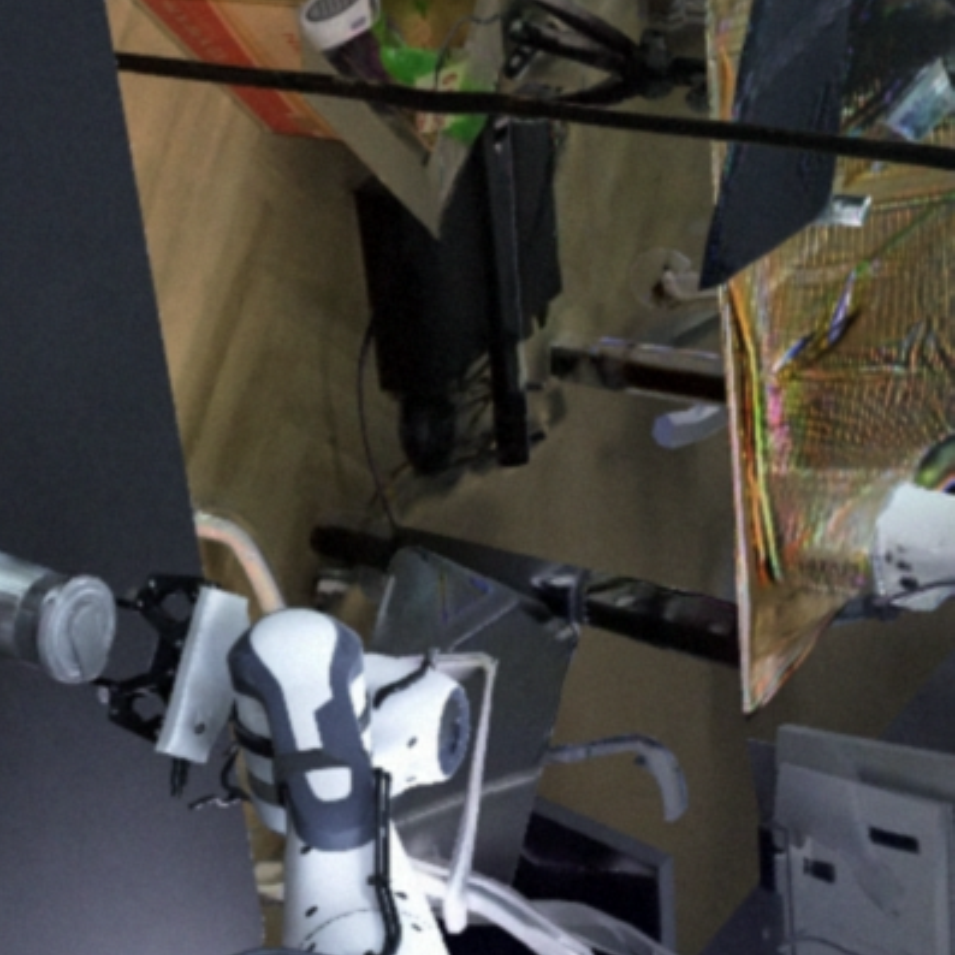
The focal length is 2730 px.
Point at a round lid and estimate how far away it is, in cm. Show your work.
Pixel: (75, 619)
Endpoints: (60, 680), (92, 577)
Apparent size = √((92 − 60)² + (680 − 577)²) = 108 px
Actual size ≈ 8.6 cm
Depth = focal length × actual size / apparent size = 2730 × 8.6 / 108 = 217.4 cm
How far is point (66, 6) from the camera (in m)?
2.399
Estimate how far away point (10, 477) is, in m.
2.454
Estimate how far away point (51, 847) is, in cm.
260.0
